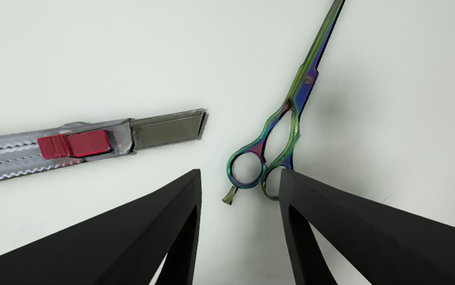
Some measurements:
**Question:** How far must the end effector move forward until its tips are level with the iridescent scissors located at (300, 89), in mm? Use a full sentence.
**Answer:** The approach depth from the fingertips to the iridescent scissors located at (300, 89) is about 90 millimetres.

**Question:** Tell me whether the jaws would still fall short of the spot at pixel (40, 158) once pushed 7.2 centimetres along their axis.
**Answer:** nope

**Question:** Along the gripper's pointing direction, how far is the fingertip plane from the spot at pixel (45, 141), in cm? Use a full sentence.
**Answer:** Along the tool axis, the spot at pixel (45, 141) sits beyond the tool tip by 4.2 centimetres.

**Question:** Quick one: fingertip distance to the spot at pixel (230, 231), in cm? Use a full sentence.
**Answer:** The spot at pixel (230, 231) lies roughly 9.6 centimetres from the fingertips.

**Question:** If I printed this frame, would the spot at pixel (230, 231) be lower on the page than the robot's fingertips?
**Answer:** Yep.

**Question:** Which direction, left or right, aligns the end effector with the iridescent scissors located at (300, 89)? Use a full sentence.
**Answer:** With the gripper as reference, the iridescent scissors located at (300, 89) sits to the right.

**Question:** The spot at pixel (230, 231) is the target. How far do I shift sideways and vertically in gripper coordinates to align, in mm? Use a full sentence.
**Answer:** In the end effector's frame, pointing the fingers straight at the spot at pixel (230, 231) calls for a shift of 3 millimetres left and 81 millimetres down.

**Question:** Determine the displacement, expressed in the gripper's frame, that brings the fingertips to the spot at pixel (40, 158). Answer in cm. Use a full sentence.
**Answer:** In the tool frame, the offset from the fingertips to the spot at pixel (40, 158) is 11.5 centimetres left, 1.2 centimetres down and 4.1 centimetres forward.

